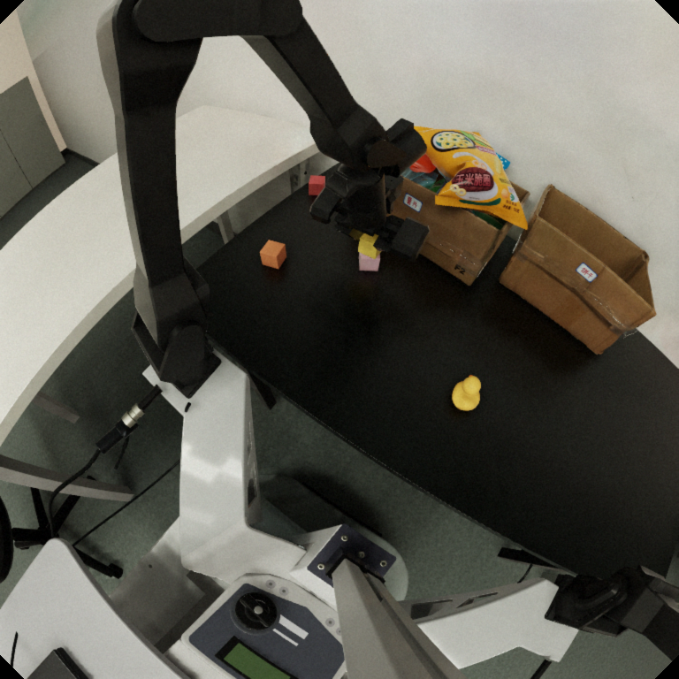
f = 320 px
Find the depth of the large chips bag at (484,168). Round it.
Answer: approx. 42 centimetres
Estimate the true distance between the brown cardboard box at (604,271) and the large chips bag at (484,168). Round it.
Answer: approx. 27 centimetres
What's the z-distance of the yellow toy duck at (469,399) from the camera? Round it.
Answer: approx. 44 centimetres
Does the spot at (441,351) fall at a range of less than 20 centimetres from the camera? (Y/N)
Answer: N
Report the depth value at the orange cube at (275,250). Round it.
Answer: approx. 55 centimetres
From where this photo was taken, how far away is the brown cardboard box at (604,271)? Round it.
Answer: approx. 40 centimetres
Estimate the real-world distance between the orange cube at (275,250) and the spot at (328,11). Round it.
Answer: approx. 59 centimetres
